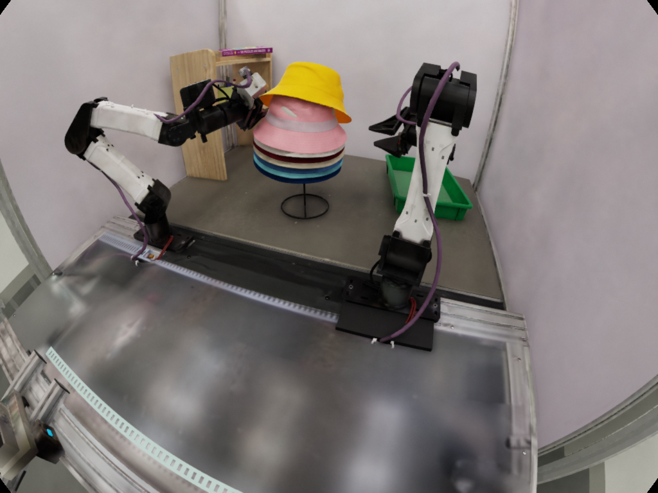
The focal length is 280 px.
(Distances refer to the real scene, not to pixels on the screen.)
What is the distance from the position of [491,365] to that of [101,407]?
704 mm

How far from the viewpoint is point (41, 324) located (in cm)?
39.3

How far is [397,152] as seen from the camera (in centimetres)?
70.7

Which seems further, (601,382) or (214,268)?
(214,268)

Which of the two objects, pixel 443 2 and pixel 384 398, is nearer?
pixel 384 398

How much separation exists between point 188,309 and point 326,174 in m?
0.439

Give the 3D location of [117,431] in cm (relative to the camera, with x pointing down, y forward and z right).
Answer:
(29.8, 28.3, -34.1)

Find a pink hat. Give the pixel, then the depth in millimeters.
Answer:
[311, 116], 562 millimeters

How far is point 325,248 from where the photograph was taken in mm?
677

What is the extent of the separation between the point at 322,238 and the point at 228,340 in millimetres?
355

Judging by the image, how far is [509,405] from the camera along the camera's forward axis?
354mm

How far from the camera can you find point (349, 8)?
80.8 centimetres

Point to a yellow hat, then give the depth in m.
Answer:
(321, 81), 0.556 m

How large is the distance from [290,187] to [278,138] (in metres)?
0.345

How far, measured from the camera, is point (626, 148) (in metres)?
0.228

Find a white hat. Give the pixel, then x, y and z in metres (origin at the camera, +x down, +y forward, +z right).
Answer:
[292, 154], at (-0.204, 0.588, -0.082)

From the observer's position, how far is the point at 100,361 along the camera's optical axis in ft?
1.223

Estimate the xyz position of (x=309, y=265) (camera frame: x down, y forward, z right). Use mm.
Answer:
(44, 642, -45)

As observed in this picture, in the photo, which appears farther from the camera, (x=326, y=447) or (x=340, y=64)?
(x=340, y=64)

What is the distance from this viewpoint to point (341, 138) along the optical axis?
645 millimetres
